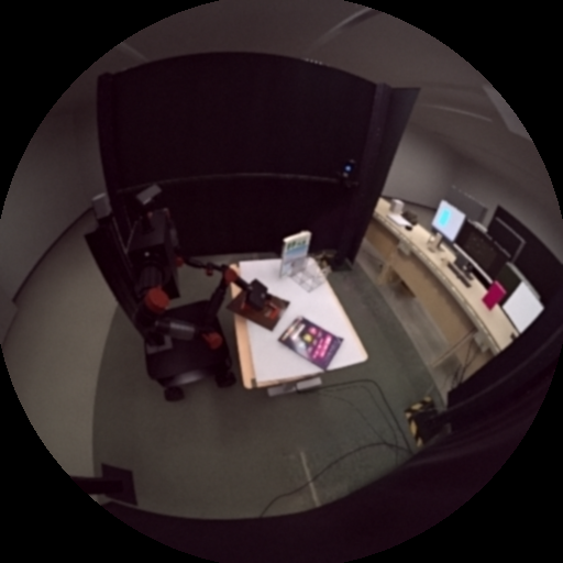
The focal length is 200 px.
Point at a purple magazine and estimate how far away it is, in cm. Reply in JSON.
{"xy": [322, 344], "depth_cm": 86.3}
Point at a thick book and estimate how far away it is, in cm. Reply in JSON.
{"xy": [289, 247], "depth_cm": 105.9}
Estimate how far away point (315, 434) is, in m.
1.072
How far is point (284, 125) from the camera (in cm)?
135.0
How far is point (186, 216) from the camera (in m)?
1.754
